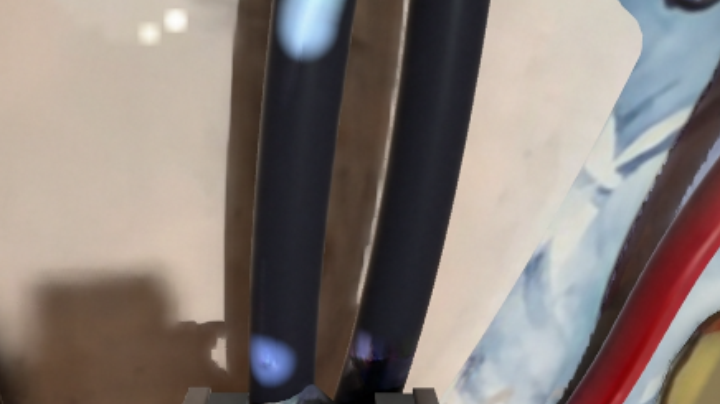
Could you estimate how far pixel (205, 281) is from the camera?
roughly 16.2 centimetres
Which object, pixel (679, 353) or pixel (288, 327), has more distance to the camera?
pixel (679, 353)
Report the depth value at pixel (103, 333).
roughly 15.8 centimetres
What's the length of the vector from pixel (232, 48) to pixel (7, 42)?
roughly 4.4 centimetres
